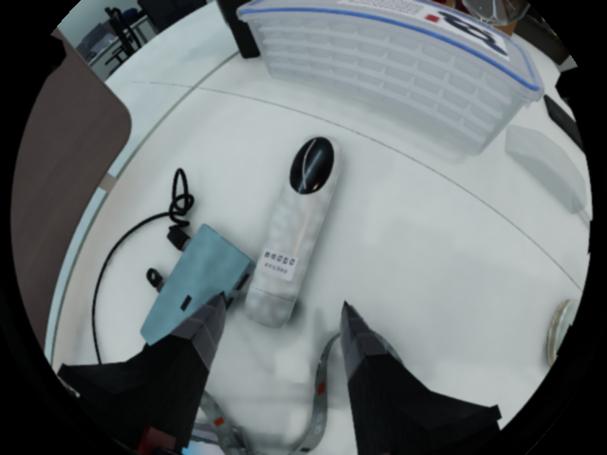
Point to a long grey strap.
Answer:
[315,431]

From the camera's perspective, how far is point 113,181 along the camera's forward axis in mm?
230

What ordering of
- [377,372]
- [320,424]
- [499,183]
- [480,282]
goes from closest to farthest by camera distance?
[377,372] < [320,424] < [480,282] < [499,183]

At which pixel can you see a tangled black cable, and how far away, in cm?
(188,195), 18.0 cm

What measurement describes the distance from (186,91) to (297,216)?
311 millimetres

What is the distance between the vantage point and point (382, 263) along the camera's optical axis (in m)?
0.154

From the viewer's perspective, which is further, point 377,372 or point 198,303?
point 198,303

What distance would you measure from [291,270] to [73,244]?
1.275 feet

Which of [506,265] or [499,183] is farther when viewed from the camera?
[499,183]

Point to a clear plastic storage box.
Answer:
[373,80]

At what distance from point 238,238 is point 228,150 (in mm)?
99

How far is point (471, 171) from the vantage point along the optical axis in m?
0.164

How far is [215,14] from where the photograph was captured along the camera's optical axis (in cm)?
46.7

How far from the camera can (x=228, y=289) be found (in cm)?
14.7

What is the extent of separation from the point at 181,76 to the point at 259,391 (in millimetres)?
490

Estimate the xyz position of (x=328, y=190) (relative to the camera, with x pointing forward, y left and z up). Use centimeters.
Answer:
(15.7, -1.8, 2.7)

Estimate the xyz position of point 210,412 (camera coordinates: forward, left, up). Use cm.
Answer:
(11.8, 7.3, -14.6)

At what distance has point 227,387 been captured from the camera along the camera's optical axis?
13.8 centimetres

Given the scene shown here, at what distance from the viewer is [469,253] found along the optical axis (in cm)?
14.3

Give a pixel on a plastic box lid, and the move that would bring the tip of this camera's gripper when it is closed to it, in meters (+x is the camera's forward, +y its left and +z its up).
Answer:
[432, 17], offset (-0.008, -0.117, 0.213)

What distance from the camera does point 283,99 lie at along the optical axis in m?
0.224
